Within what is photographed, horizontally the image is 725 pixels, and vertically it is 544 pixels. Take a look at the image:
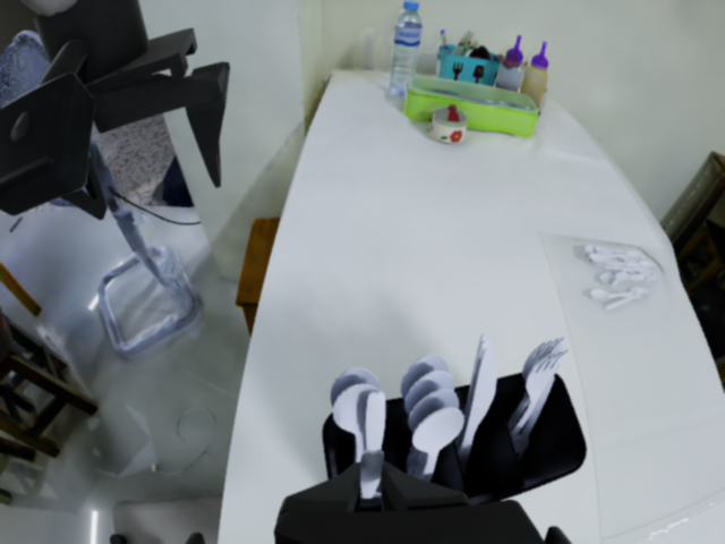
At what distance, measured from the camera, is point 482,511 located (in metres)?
0.081

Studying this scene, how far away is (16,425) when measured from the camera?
2.170 feet

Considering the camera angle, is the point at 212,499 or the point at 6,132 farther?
the point at 212,499

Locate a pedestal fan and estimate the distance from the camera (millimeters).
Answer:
(137, 243), 1079 millimeters

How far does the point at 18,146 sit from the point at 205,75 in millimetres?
98

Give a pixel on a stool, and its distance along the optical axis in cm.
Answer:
[10,356], 61.7 cm

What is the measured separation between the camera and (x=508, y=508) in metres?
0.079

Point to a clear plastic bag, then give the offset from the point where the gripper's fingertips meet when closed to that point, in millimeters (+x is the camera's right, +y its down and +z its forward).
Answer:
(625,368), offset (341, 28, 212)

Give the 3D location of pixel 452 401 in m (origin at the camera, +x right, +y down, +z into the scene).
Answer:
(0.054, 0.077, 0.200)

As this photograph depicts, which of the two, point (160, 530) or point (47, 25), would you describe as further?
point (160, 530)

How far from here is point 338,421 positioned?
8.09 inches

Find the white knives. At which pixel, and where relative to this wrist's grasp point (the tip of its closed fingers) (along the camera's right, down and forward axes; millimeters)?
(480, 397), offset (77, -14, 67)

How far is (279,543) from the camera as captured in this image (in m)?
0.074

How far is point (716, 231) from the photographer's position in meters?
1.047

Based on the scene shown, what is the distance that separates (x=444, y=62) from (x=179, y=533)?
4.311 feet

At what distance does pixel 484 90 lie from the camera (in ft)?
2.263

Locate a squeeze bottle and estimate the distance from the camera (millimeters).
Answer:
[532,71], 677 millimeters

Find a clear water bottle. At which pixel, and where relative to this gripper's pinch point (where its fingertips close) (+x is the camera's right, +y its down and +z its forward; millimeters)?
[411,20], offset (102, -640, 479)

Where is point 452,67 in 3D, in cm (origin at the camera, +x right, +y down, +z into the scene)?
(22.1, -50.2, 76.5)

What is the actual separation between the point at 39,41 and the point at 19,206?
2.685ft

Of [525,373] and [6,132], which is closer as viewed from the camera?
[6,132]

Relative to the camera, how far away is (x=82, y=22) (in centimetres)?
9.8

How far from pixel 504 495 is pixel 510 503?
138 mm
